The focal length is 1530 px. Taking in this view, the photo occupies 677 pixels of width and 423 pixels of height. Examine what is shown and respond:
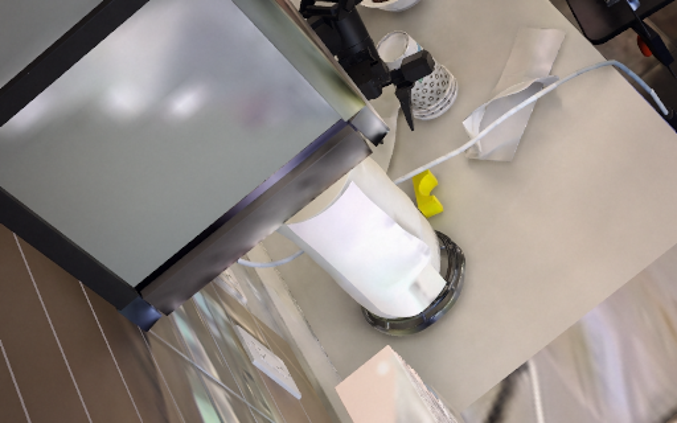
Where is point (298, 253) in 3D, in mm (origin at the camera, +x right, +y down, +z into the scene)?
(-57, 59, 2157)

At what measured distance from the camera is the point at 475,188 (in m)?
2.286

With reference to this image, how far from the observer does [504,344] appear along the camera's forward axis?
6.949 ft

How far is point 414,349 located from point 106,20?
0.984 m

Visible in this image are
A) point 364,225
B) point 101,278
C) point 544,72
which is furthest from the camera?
point 544,72

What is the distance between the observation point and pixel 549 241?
2.167 m

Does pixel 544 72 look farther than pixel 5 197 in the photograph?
Yes

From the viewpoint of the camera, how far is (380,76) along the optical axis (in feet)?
7.098

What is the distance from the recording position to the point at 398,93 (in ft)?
7.272

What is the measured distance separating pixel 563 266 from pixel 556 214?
0.291 ft

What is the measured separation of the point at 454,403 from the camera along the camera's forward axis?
2.111 m

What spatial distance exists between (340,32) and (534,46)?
0.341 meters

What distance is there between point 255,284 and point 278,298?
0.136 feet

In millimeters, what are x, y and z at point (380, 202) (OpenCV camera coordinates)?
(55, -11, 2038)

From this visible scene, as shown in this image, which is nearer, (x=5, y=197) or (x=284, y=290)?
(x=5, y=197)

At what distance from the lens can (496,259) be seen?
219.9 centimetres

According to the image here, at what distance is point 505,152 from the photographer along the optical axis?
89.97 inches
